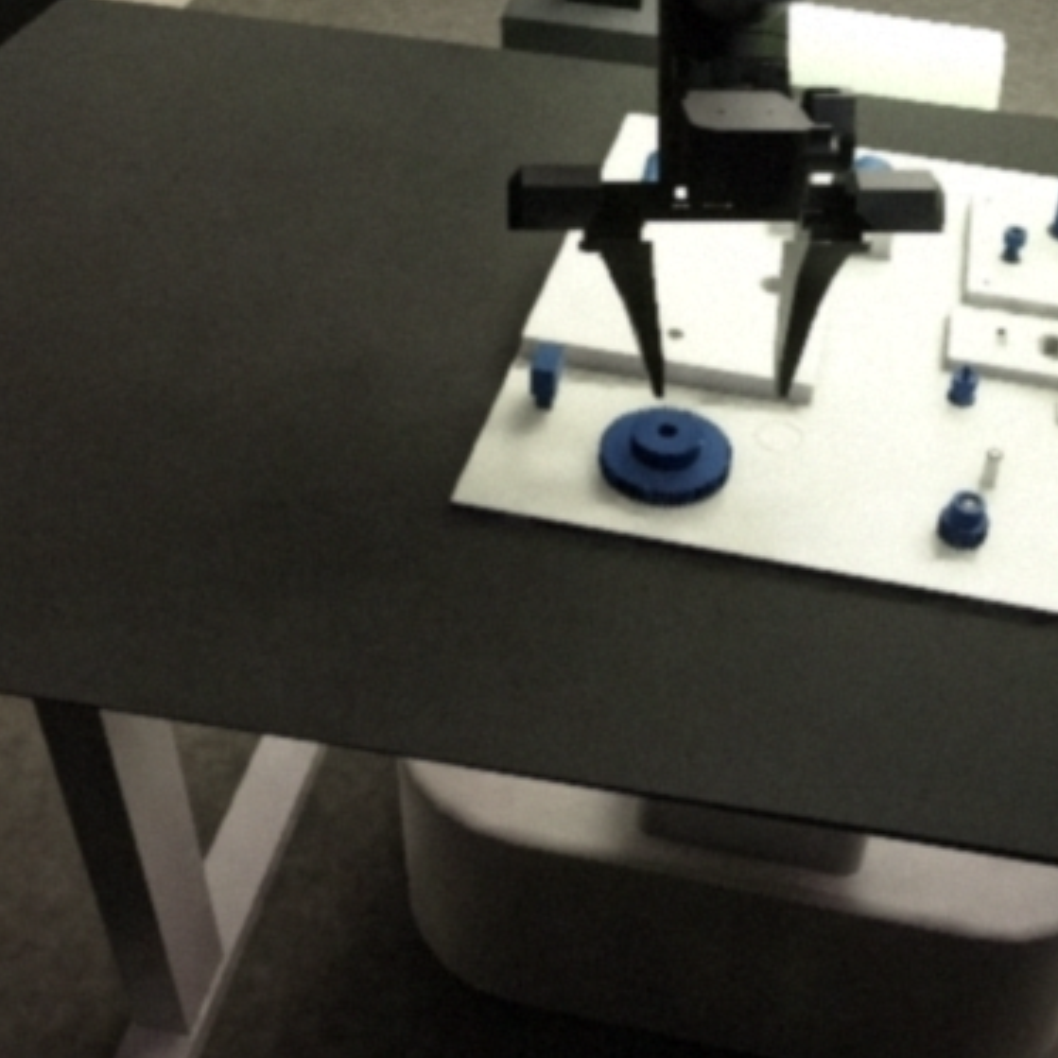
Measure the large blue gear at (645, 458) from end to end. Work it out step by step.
Real span: about 6.1 cm
Edges: (599, 458), (731, 458)
Span in the image = 731 - 599 = 132 px
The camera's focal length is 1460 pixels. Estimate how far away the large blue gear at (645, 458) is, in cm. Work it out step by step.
Distance from the camera = focal length * real span / span in the image = 1460 * 6.1 / 132 = 67.5 cm
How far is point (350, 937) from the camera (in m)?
1.431
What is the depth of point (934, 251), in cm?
85.3
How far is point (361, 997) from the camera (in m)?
1.384
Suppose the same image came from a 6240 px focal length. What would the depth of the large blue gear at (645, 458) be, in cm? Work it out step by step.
Distance from the camera = focal length * real span / span in the image = 6240 * 6.1 / 132 = 288.4 cm
